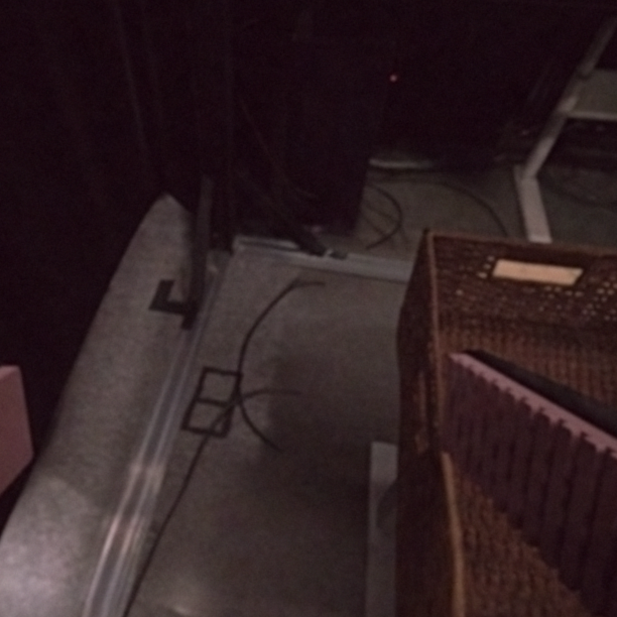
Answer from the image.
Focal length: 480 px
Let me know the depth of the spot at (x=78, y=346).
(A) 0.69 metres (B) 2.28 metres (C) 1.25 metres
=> C
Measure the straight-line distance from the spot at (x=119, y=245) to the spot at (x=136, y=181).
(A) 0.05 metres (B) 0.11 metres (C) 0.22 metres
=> C
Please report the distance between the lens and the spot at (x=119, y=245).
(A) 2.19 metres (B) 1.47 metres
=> B
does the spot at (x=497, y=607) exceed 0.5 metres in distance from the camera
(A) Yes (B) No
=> B
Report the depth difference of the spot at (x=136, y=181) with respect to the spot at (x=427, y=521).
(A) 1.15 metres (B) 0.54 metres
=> A
